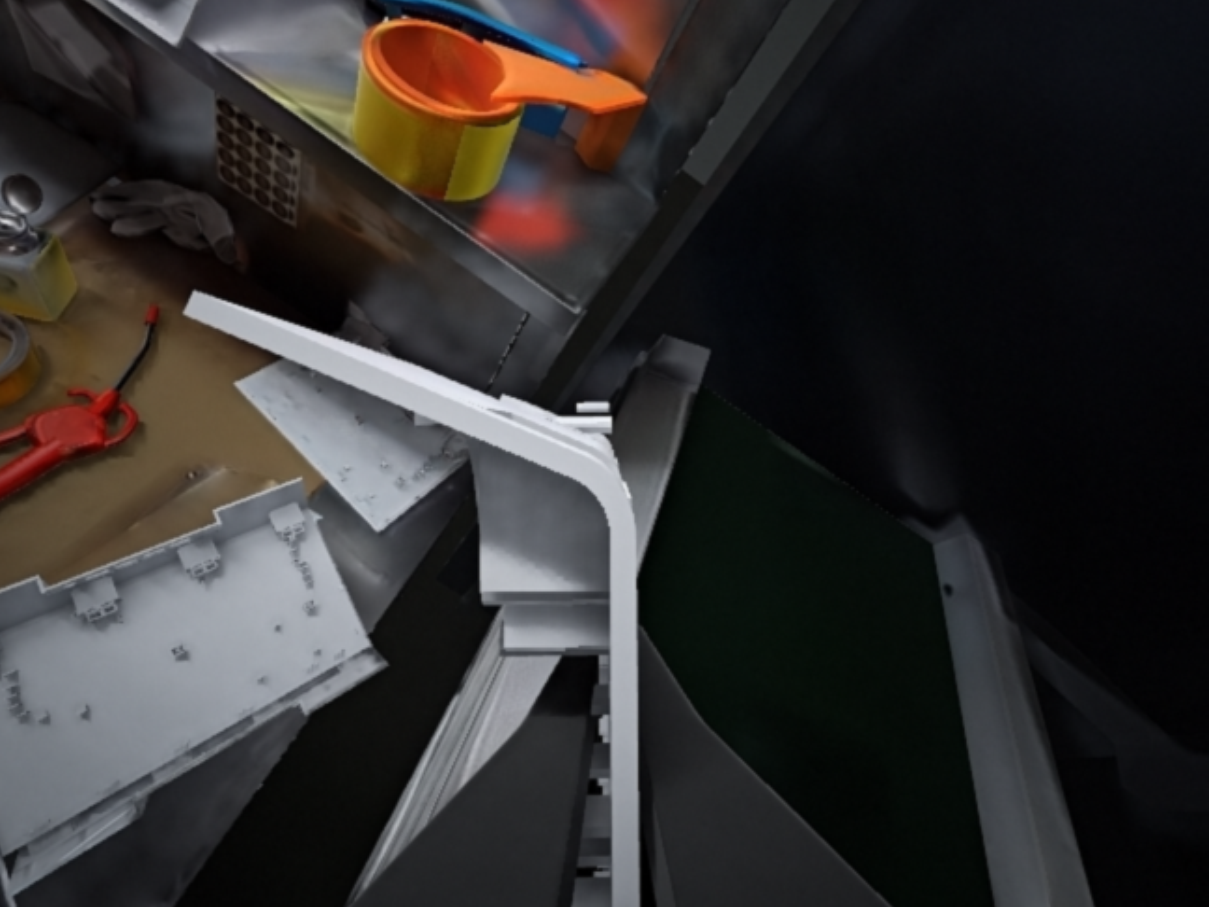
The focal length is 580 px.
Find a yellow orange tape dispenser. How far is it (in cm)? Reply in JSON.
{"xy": [458, 133], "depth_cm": 30.6}
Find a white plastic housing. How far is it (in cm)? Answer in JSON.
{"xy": [536, 512], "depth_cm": 6.1}
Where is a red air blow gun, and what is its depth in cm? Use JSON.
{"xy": [60, 435], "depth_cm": 51.6}
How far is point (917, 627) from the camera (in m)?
0.569
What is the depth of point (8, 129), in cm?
63.7
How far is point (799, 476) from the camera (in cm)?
63.3
